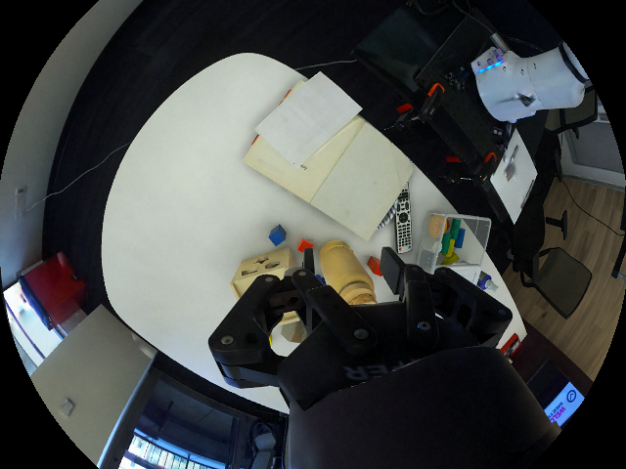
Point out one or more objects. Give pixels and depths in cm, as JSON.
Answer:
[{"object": "chair", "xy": [531, 238], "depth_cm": 100.7}, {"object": "white square board", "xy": [513, 165], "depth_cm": 40.8}, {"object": "clear plastic bin", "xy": [470, 225], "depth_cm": 56.5}, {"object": "white paper", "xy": [313, 125], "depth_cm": 45.4}, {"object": "yellow water bottle", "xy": [338, 269], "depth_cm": 43.1}, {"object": "cream book", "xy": [368, 188], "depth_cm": 50.7}]

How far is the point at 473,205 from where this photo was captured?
55.43 inches

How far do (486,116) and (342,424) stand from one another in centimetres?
62.1

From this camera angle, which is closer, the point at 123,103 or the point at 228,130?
the point at 228,130

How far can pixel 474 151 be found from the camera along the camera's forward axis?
396 mm

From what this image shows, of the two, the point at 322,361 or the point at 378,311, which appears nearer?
the point at 322,361

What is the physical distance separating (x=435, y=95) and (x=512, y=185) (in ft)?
1.183

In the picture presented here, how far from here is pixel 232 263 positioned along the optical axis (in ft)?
1.900

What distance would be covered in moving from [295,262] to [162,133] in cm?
52.5

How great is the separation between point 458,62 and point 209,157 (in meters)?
0.660

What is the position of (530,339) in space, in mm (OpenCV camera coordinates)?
(1609, 778, 900)

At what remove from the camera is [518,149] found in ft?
1.297

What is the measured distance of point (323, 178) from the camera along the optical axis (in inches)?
19.38

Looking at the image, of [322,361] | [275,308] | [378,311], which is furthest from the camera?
[275,308]

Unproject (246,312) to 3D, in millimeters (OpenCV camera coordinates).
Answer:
(-28, 33, 87)

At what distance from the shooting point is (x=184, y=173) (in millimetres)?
495

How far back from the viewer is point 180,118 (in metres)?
0.450

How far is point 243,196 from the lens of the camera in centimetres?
53.0
